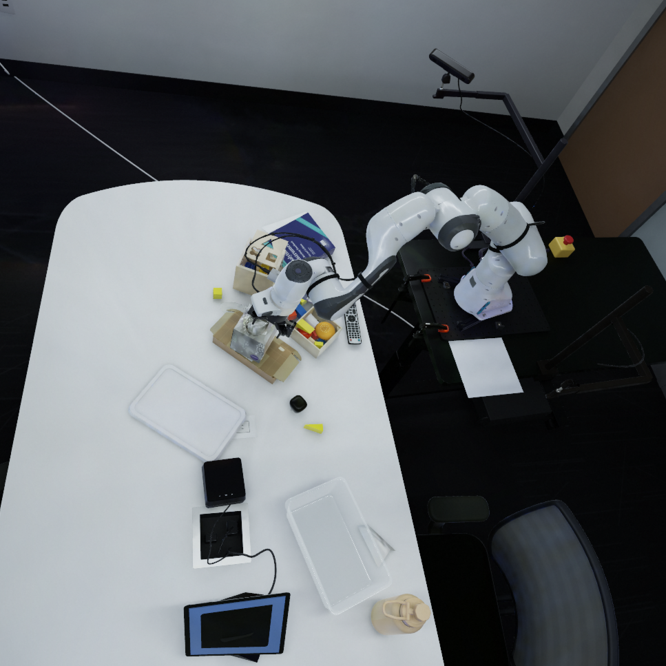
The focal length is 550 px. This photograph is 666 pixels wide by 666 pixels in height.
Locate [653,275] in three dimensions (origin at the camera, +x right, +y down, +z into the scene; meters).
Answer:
(1.372, -0.245, 2.362)

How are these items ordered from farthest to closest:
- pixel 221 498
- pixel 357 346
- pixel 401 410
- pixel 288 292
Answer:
pixel 401 410, pixel 357 346, pixel 221 498, pixel 288 292

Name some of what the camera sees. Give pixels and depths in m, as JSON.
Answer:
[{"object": "clear plastic bin", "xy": [359, 576], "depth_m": 1.610}, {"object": "black tablet", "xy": [251, 615], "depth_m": 1.363}, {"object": "white flat board", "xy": [205, 425], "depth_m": 1.709}, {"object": "brown box", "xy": [282, 361], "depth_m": 1.846}]

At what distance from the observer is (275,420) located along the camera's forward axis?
1.787m

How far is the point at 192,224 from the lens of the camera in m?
2.095

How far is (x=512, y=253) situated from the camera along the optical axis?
1629mm

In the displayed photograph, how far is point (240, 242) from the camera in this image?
2106mm

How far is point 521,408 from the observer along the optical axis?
267.4 cm

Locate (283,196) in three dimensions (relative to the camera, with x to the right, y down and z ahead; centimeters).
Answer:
(-20.5, -56.5, 227.5)

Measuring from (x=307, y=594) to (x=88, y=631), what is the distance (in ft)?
1.877

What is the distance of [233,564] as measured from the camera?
1545 millimetres

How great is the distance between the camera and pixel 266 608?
1.369 meters

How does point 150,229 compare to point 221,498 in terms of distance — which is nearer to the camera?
point 221,498

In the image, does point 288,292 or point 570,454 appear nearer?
point 288,292

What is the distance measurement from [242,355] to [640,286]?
5.513ft

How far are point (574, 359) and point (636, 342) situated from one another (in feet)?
1.060

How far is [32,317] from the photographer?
2541mm

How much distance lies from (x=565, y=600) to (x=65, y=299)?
5.939ft
